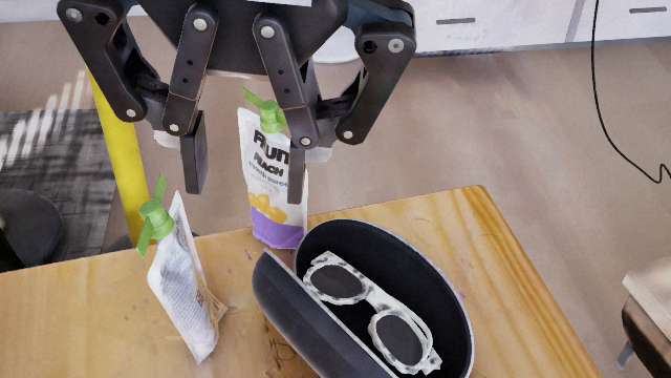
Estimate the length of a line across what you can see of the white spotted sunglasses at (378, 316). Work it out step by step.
Actual size ≈ 12.1 cm
Edges: (314, 258), (436, 369)
Size in the image = √((436 − 314)² + (369 − 258)²) = 165 px
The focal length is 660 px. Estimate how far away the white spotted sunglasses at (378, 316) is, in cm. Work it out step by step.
Distance from the camera = focal length × actual size ÷ size in the image = 660 × 12.1 ÷ 165 = 48.4 cm
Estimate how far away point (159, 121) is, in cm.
29.1
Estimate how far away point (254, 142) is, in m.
0.518
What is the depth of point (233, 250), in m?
0.546
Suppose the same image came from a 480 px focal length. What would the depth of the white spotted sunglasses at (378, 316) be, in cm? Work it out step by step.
Distance from the camera = focal length × actual size ÷ size in the image = 480 × 12.1 ÷ 165 = 35.2 cm
